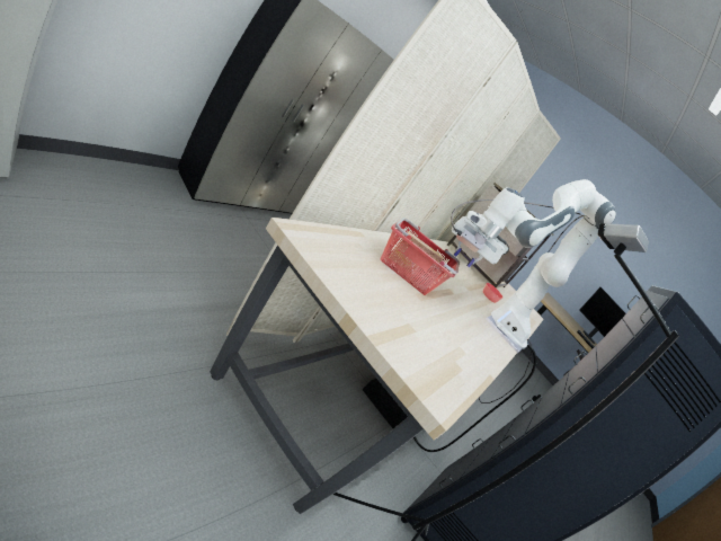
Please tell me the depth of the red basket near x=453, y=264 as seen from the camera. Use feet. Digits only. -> 4.4
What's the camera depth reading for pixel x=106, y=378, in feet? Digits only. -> 3.4
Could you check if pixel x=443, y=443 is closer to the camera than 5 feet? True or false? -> false
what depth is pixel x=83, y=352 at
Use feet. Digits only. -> 3.4
